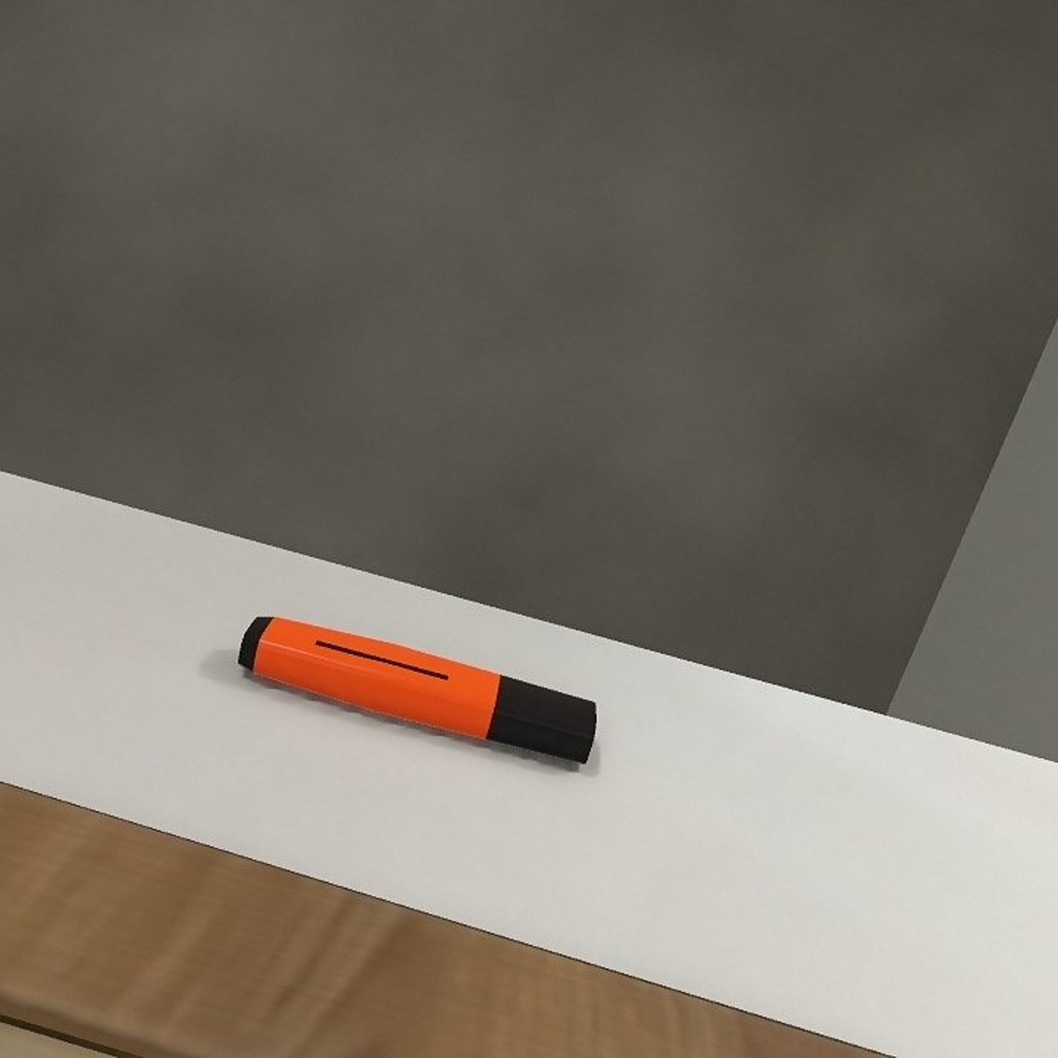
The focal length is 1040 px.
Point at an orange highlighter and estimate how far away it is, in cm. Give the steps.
Position in the image: (559, 725)
Endpoints: (345, 667), (594, 733)
Span in pixels = √((594 - 345)² + (733 - 667)²) = 258 px
Actual span ≈ 8.2 cm
Depth = focal length · actual span / span in pixels = 1040 · 8.2 / 258 = 33.1 cm
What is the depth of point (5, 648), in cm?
32.6
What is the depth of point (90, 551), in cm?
40.4
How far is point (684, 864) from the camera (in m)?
0.298
